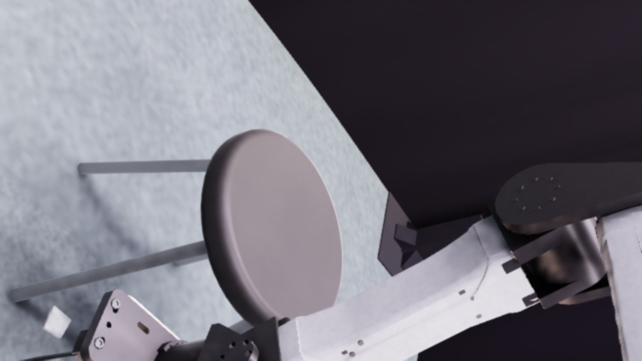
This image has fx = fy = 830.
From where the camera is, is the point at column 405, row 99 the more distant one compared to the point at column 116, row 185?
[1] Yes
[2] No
1
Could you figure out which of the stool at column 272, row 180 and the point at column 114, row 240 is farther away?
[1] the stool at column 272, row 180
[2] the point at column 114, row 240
2
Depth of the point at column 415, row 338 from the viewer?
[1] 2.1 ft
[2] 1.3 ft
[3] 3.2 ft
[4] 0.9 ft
1
